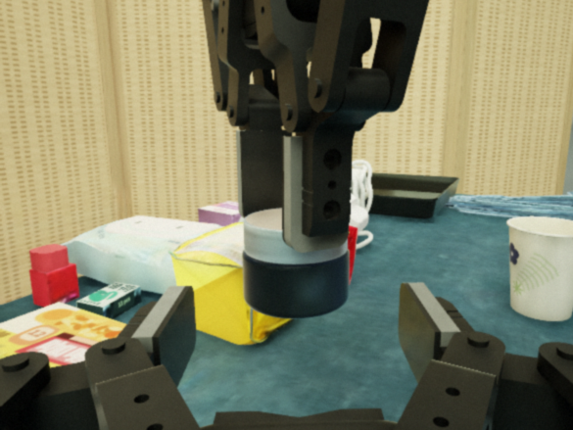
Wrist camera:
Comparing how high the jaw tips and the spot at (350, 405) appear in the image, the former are higher.
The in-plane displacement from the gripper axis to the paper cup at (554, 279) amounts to 229 mm to the right and 81 mm down.
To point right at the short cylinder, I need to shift 5 mm to the right and 4 mm up.
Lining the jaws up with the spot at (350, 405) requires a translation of 34 mm to the right and 123 mm down.
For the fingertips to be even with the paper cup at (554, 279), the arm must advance 234 mm.
